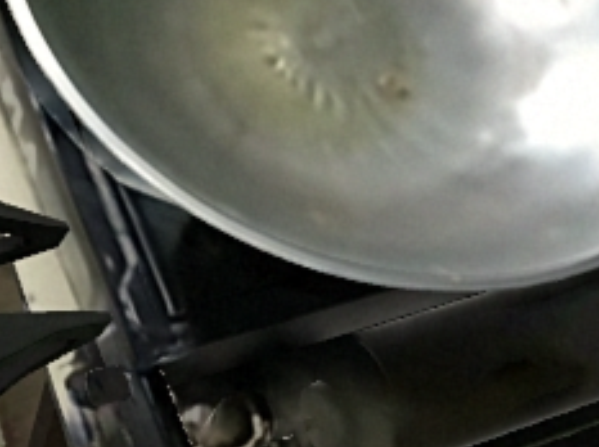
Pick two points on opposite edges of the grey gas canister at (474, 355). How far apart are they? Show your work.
Physical size ≈ 6.4 cm
Opposite edges: (456, 300), (501, 434)
Size in the image = sqrt((501 - 456)^2 + (434 - 300)^2) = 141 px
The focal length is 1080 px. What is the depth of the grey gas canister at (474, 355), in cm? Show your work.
Depth = focal length * physical size / size in the image = 1080 * 6.4 / 141 = 49.0 cm
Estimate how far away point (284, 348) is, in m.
0.527
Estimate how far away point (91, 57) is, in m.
0.447
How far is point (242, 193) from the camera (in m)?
0.444
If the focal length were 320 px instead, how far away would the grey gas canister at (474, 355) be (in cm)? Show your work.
Depth = focal length * physical size / size in the image = 320 * 6.4 / 141 = 14.5 cm
